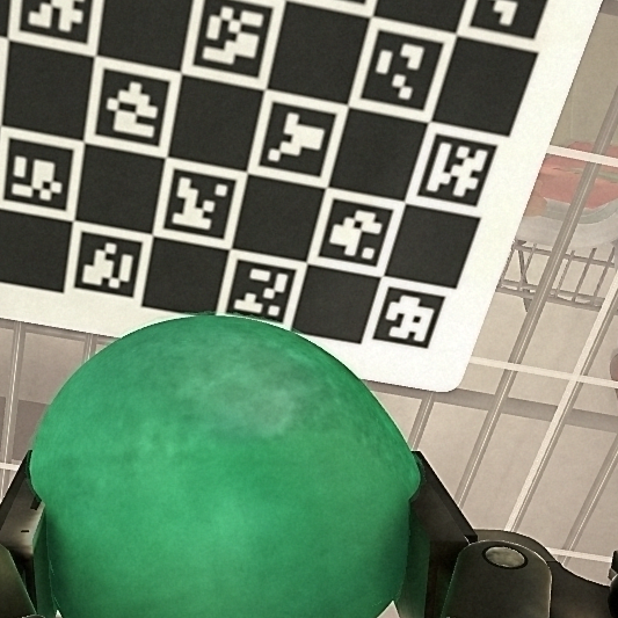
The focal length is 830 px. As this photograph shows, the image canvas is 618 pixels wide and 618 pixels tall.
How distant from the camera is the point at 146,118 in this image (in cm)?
19.5

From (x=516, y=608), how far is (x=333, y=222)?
0.12 m

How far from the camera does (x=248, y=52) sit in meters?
0.19

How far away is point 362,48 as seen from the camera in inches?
7.71

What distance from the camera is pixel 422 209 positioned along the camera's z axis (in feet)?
0.70

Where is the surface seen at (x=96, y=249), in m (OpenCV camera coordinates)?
(-0.054, -0.015, 0.206)

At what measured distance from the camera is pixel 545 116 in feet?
0.68

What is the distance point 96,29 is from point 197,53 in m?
0.02

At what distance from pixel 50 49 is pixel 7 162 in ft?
0.10

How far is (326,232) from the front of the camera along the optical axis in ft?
0.70

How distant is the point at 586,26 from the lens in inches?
7.91

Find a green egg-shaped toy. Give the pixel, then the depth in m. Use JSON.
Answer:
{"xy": [230, 486], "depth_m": 0.115}

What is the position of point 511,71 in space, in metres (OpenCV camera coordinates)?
(0.046, -0.055, 0.203)

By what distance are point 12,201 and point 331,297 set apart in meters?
0.09

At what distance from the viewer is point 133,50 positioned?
18.9 cm
